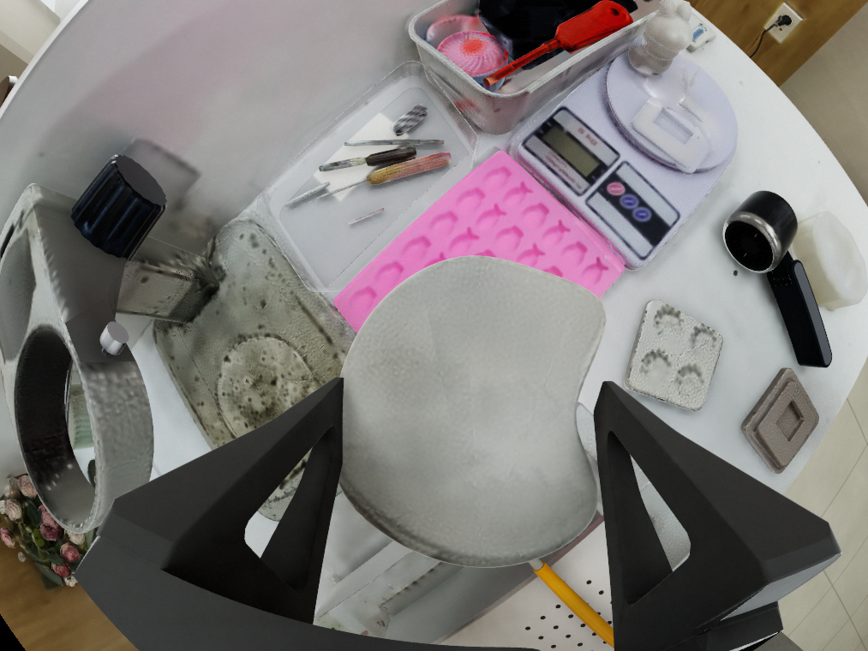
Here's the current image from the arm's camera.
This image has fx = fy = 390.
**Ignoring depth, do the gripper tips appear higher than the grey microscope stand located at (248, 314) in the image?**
No

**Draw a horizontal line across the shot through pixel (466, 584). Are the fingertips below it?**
No

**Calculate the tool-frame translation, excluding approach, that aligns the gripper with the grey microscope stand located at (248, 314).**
7.5 in to the left; 2.9 in down

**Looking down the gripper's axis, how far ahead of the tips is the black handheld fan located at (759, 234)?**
6.8 in

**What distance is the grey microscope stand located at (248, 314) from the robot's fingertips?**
10.0 in

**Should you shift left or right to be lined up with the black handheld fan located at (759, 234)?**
Right

